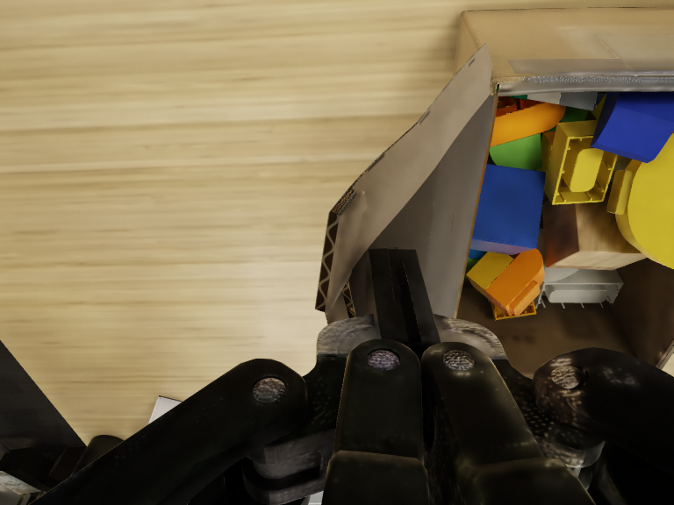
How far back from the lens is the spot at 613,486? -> 7.8 cm
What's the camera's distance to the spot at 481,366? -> 7.5 cm
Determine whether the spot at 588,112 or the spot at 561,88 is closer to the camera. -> the spot at 561,88
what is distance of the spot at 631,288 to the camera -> 36.8 cm
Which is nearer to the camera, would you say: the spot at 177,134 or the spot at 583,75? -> the spot at 583,75
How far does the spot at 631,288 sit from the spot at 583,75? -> 22.8 cm
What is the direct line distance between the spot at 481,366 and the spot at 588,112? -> 30.2 cm
